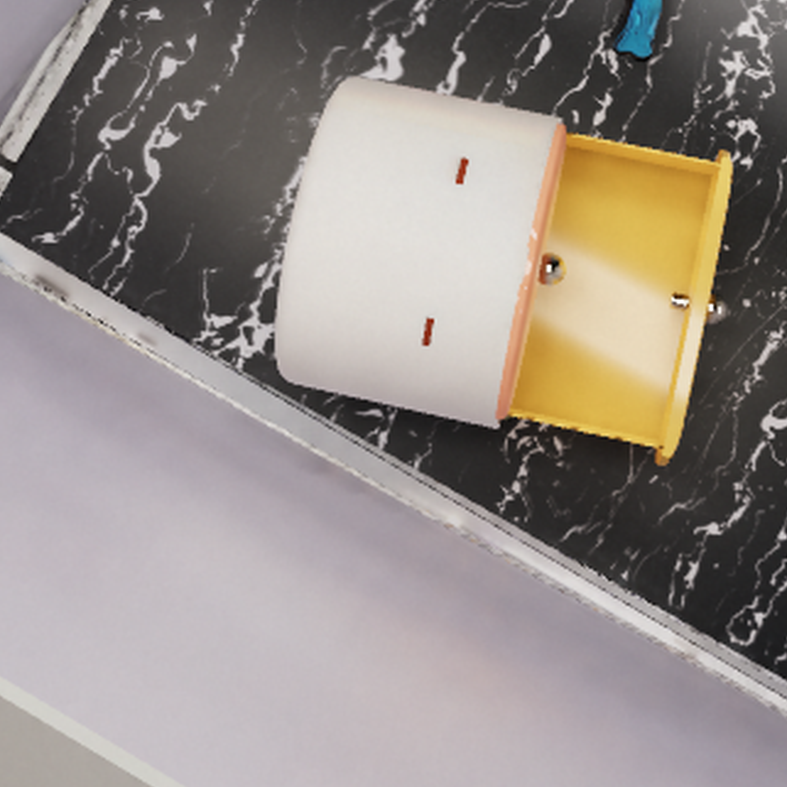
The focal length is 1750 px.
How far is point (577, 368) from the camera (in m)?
1.360
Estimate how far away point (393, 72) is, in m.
1.501
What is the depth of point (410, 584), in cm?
121.9
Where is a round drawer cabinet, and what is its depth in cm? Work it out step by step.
Position in the image: (489, 292)
Endpoints: (289, 226), (725, 314)
Span in pixels = √((725 - 289)² + (314 - 226)²) = 445 px
Real span ≈ 33.7 cm
Depth = focal length × real span / span in pixels = 1750 × 33.7 / 445 = 132.5 cm
